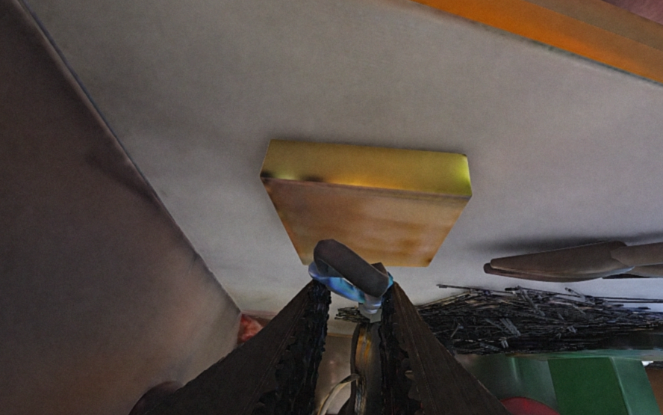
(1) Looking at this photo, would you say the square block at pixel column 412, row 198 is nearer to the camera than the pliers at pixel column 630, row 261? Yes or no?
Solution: yes
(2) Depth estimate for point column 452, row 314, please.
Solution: Approximately 0.316 meters.
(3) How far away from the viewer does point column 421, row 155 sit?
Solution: About 0.099 meters from the camera.
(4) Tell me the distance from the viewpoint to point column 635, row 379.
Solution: Maybe 0.354 meters.
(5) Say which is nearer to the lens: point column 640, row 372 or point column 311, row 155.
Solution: Going with point column 311, row 155.
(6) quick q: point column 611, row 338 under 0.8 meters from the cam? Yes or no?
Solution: yes
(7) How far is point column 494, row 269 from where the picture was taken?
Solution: Somewhere near 0.158 meters.
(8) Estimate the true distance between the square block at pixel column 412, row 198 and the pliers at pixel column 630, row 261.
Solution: That's roughly 0.127 meters.
